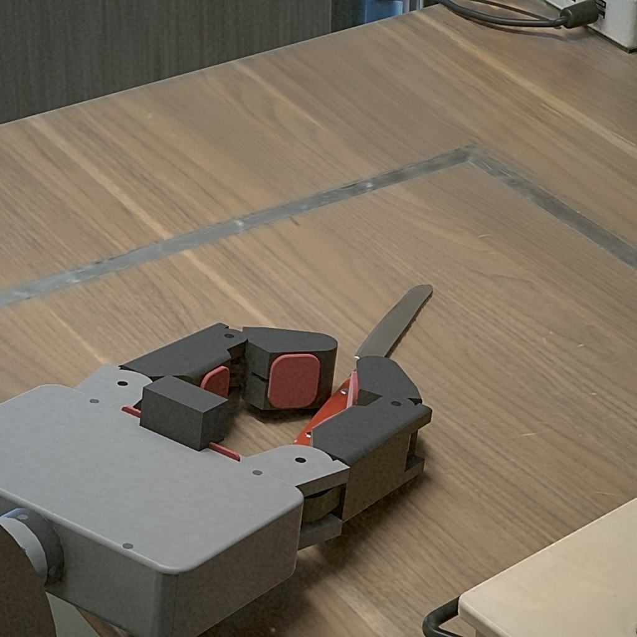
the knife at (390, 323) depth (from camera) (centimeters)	140
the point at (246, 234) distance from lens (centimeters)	149
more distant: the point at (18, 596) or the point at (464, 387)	point at (464, 387)
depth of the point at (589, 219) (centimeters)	151
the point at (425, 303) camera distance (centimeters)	142
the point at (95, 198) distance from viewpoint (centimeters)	153
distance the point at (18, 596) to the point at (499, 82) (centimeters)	124
